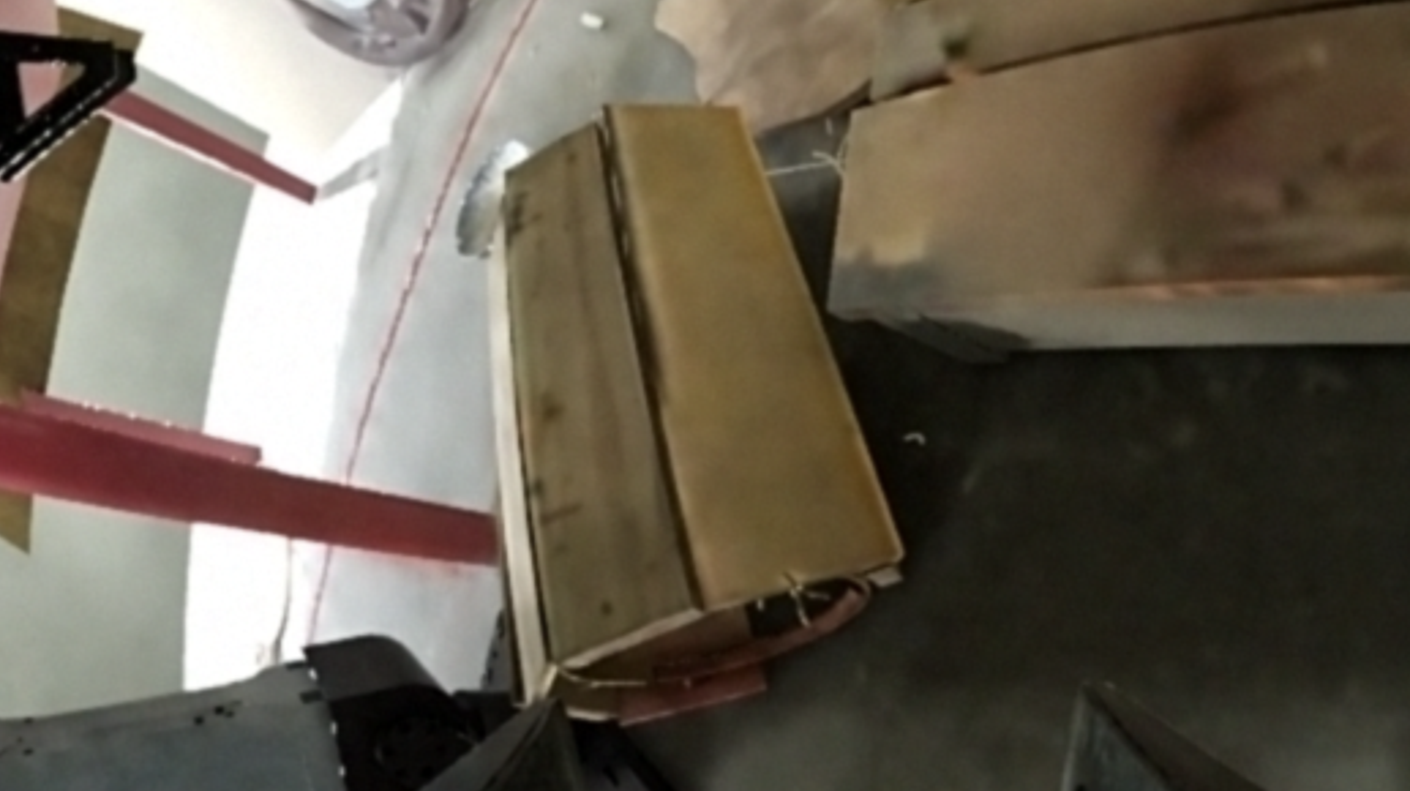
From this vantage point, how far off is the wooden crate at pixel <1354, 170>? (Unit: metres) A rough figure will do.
Approximately 0.15 metres
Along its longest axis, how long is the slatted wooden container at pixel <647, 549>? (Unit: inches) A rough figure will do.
Approximately 10 inches
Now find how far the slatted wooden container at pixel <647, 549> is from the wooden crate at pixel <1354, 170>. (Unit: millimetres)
Approximately 211 millimetres
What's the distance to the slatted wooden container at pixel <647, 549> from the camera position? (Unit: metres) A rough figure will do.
Approximately 0.24 metres
